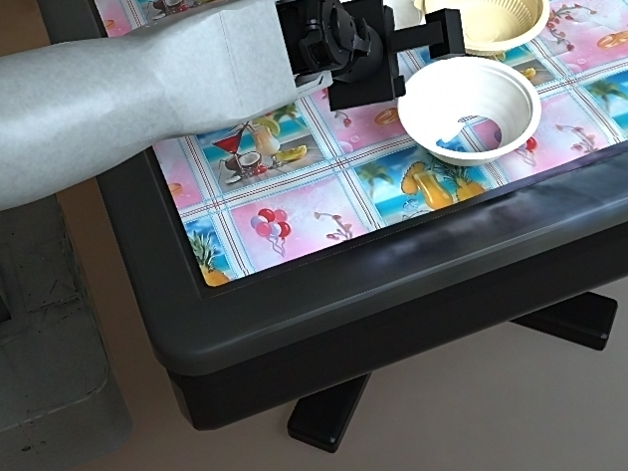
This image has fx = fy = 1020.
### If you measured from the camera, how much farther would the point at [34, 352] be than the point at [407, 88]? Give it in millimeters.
432 millimetres

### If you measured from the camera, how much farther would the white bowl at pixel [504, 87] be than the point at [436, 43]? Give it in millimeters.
238 millimetres

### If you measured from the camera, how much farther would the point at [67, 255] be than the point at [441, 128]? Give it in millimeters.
505 millimetres

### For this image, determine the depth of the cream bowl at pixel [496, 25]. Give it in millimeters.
1280 millimetres

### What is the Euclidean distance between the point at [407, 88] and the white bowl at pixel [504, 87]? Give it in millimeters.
113 millimetres

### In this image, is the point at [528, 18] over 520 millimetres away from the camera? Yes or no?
Yes

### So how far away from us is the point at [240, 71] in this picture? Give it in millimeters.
782 millimetres

